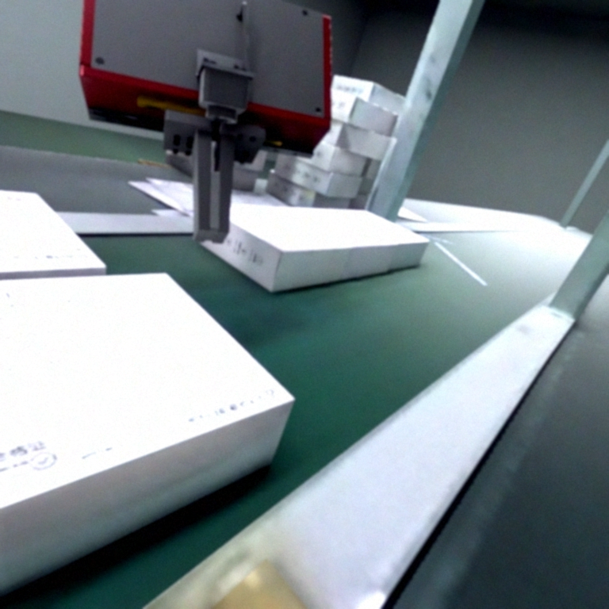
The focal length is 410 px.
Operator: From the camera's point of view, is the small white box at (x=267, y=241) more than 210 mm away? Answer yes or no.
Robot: yes
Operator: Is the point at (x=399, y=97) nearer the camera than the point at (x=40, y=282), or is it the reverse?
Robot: the point at (x=40, y=282)
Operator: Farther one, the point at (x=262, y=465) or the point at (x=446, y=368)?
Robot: the point at (x=446, y=368)
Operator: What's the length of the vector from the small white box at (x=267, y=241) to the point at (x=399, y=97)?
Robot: approximately 655 mm
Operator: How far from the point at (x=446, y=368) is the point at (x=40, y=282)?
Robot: approximately 314 mm
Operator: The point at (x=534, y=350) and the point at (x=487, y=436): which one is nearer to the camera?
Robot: the point at (x=487, y=436)
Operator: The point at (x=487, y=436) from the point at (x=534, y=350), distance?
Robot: approximately 223 mm
